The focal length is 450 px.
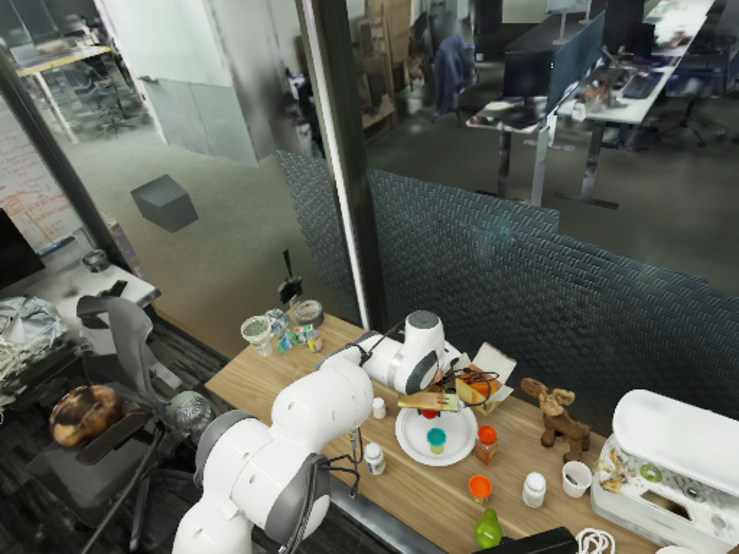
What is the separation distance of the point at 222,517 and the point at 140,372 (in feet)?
4.904

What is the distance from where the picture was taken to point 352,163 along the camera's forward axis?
46.77 inches

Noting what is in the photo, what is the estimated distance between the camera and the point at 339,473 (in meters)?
1.163

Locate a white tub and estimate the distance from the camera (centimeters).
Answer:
(582, 471), 104.9 centimeters

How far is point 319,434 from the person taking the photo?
0.653 m

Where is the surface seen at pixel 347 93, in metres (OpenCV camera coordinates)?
(-0.054, -0.444, 1.088)

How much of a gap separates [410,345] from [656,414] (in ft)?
1.564

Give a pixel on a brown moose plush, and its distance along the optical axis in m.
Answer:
(556,426), 1.088 m

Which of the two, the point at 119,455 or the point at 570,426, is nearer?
the point at 570,426

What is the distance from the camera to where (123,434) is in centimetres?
173.7

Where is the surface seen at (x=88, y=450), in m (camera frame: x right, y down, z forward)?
(-1.051, 0.651, 1.689)

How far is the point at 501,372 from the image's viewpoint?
4.033 feet

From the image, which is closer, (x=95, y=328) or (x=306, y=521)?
(x=306, y=521)

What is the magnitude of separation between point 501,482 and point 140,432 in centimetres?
143.8

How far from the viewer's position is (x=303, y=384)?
2.224 feet

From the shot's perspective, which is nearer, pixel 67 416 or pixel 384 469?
pixel 384 469

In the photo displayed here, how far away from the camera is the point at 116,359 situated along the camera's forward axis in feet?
6.541

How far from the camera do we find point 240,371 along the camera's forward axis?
147.3 centimetres

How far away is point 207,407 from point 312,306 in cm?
77.6
